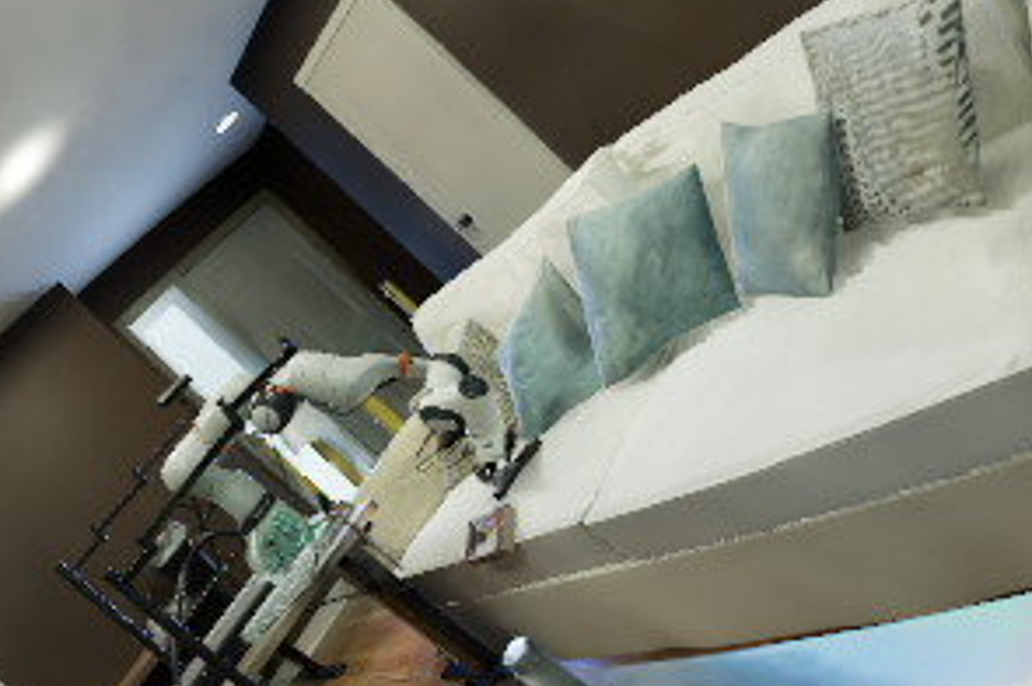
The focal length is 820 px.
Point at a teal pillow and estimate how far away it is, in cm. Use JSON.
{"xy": [799, 260], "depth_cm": 139.2}
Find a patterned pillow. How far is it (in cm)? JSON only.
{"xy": [907, 141], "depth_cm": 118.3}
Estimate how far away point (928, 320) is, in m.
1.041
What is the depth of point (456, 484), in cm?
242.8
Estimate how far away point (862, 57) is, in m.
1.234
